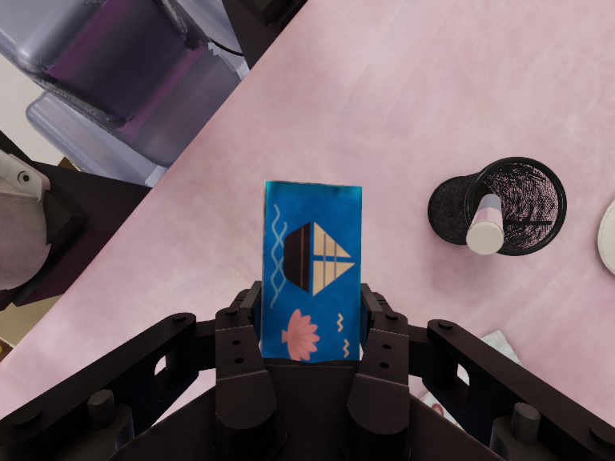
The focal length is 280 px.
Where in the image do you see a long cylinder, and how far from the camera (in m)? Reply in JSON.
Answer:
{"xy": [491, 207], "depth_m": 0.236}

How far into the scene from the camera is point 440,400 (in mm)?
99

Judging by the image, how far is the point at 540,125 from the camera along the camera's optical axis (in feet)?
1.139

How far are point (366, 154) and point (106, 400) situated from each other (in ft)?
1.109

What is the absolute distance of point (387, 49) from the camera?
0.347 metres

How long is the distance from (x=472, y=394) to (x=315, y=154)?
30.6 centimetres

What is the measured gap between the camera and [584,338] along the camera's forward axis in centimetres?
35.3

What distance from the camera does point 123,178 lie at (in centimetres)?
69.7

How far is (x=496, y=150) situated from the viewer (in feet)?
1.144

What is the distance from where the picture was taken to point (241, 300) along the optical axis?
0.136 meters

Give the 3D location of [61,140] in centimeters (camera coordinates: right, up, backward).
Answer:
(-61.3, 22.4, -69.2)

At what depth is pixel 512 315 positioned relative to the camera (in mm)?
354

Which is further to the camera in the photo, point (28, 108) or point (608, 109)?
point (28, 108)

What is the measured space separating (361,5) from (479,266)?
356 millimetres

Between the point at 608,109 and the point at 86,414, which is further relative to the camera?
the point at 608,109

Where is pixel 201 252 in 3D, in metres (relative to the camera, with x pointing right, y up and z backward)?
(-0.135, -0.028, -0.357)

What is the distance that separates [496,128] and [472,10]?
0.147 m

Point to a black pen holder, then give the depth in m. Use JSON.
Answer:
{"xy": [458, 197], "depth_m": 0.285}

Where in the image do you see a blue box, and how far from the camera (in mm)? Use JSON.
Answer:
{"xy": [303, 330], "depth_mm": 133}

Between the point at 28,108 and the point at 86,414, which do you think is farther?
the point at 28,108
